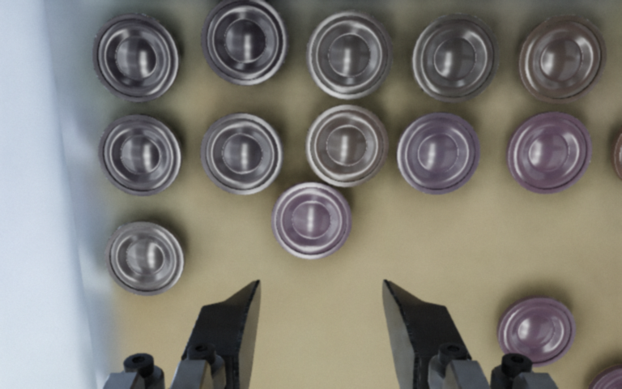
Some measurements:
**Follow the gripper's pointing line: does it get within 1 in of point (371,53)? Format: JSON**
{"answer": false}

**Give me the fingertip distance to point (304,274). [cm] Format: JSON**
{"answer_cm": 5.8}

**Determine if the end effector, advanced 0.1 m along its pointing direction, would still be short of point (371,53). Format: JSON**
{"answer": false}

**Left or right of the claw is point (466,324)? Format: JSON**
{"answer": "right"}

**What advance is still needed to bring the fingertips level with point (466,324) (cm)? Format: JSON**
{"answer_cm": 5.4}

